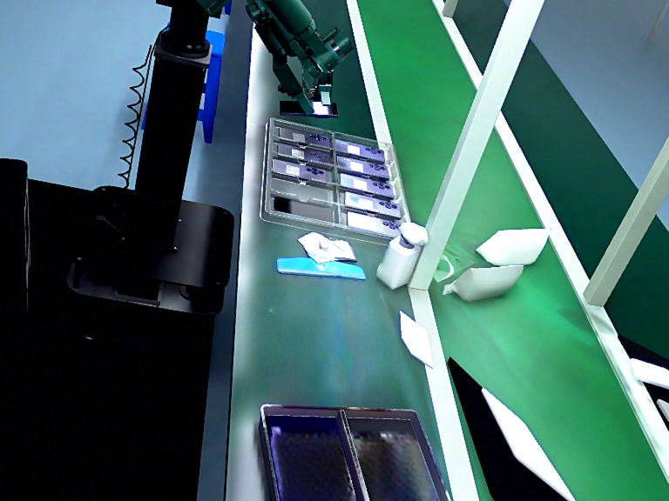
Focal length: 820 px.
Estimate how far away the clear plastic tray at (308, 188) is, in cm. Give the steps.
True span ~ 42.6 cm
Edges: (263, 168), (405, 197)
Span in pixels = sqrt((405 - 263)**2 + (197 - 168)**2) = 145 px
Depth = focal length * true span / span in pixels = 820 * 42.6 / 145 = 240.9 cm
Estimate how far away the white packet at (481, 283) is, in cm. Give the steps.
True span ~ 19.2 cm
Edges: (444, 286), (515, 282)
Span in pixels = sqrt((515 - 444)**2 + (286 - 282)**2) = 71 px
Depth = focal length * true span / span in pixels = 820 * 19.2 / 71 = 221.7 cm
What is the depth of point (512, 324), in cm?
206.7
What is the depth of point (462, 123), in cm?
308.1
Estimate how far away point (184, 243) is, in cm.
259.2
